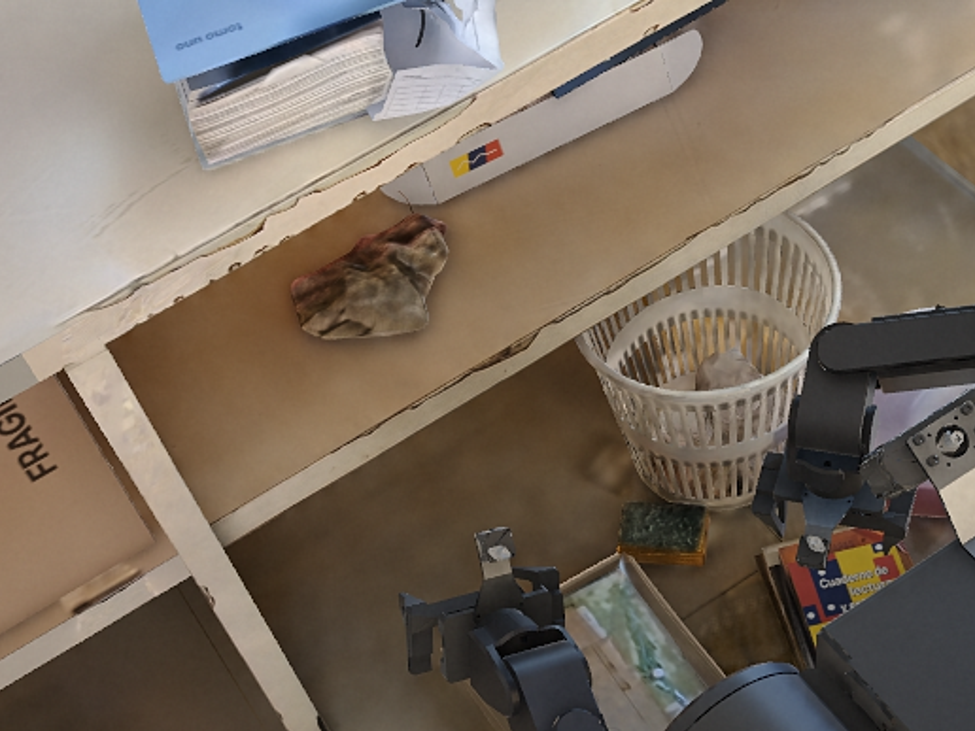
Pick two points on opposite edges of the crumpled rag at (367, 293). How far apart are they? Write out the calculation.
Actual size ≈ 16.5 cm
Opposite edges: (300, 326), (447, 255)
Apparent size = √((447 - 300)² + (326 - 255)²) = 163 px
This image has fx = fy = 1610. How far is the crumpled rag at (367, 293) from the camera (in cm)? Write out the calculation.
Depth = focal length × actual size / apparent size = 1610 × 16.5 / 163 = 163.0 cm
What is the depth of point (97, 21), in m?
1.387
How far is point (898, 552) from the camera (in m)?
1.739
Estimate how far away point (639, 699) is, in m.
1.717
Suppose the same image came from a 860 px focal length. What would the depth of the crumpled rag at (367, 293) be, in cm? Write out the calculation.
Depth = focal length × actual size / apparent size = 860 × 16.5 / 163 = 87.1 cm
